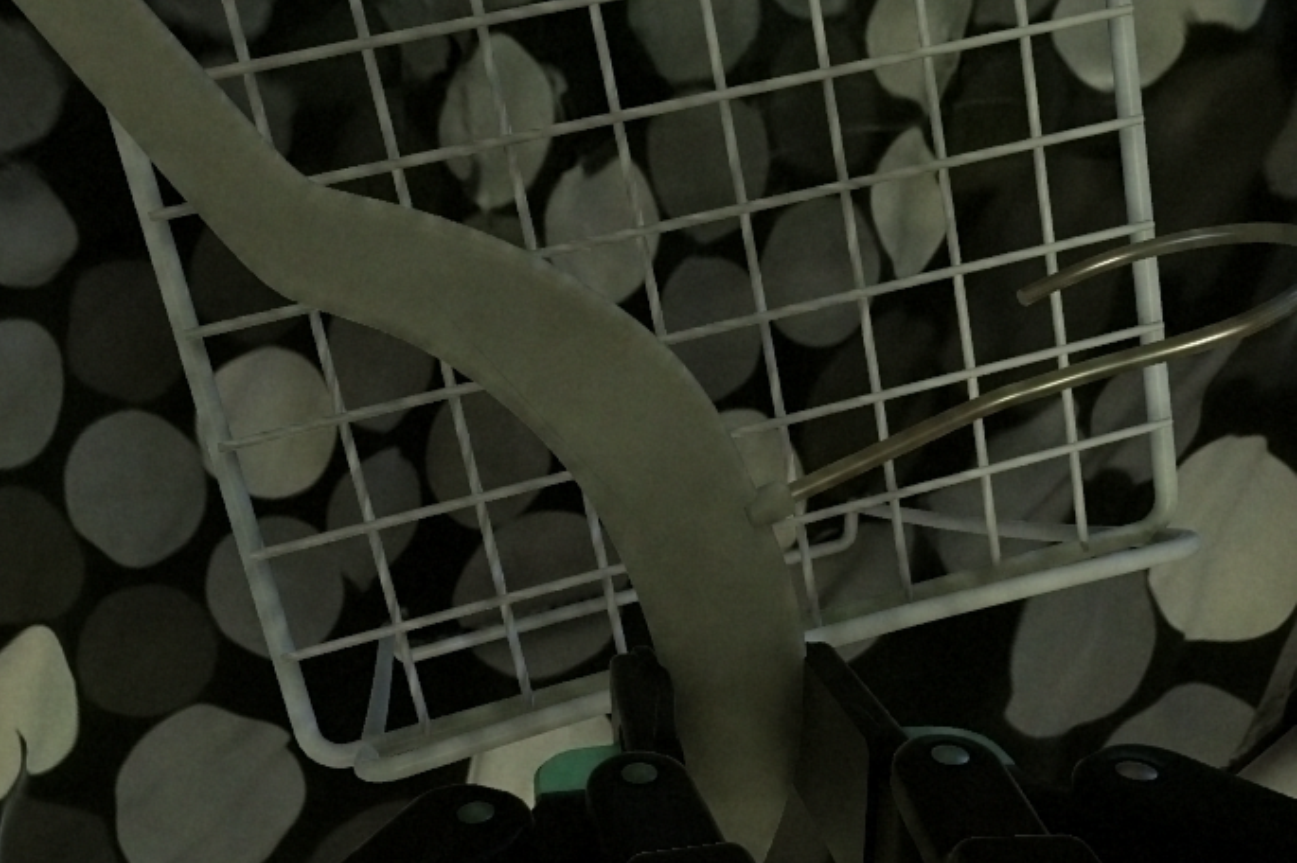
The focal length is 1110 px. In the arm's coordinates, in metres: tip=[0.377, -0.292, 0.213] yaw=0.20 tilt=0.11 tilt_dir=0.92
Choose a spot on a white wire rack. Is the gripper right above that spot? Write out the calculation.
White wire rack: at (1142, 271)
Going straight down, the gripper lands at: (599, 550)
Gap right in the image: about 0.152 m
Gap up in the image: about 0.065 m
Image right, in the arm's axes = (cos(yaw), sin(yaw)) = (cos(0.20), sin(0.20)) = (0.980, 0.199)
Image up, in the arm's axes = (-sin(yaw), cos(yaw)) = (-0.199, 0.980)
Move = gap right * image right + gap up * image up = 0.152 * (0.980, 0.199) + 0.065 * (-0.199, 0.980) = (0.136, 0.094) m
Target = tip + move = (0.377, -0.292) + (0.136, 0.094) = (0.513, -0.198) m
Distance to move = sqrt(0.136^2 + 0.094^2) = 0.165 m
Lined up (within 0.02 m)? 0.165 >= 0.02, so no
